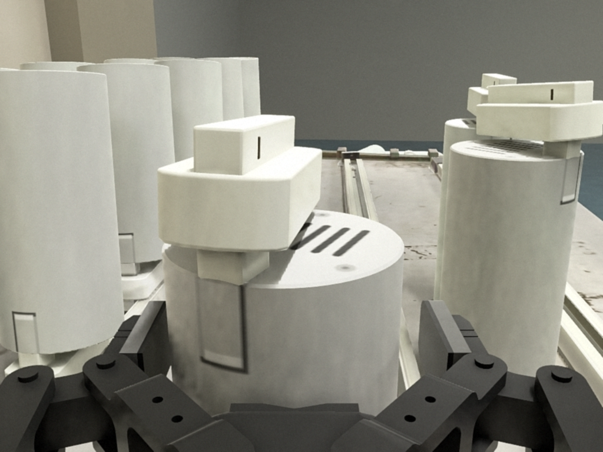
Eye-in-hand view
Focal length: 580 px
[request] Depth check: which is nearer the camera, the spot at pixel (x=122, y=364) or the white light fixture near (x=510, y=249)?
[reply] The spot at pixel (x=122, y=364), by the look of it.
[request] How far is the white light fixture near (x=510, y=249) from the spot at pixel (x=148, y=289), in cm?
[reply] Approximately 30.1 cm.
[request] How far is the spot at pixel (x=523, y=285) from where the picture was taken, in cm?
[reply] 33.2 cm from the camera.
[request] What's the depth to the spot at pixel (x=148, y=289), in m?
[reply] Maybe 0.491 m.
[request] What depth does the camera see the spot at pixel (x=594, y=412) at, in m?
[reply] Roughly 0.134 m.
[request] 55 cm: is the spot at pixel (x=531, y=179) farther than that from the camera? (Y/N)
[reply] N.
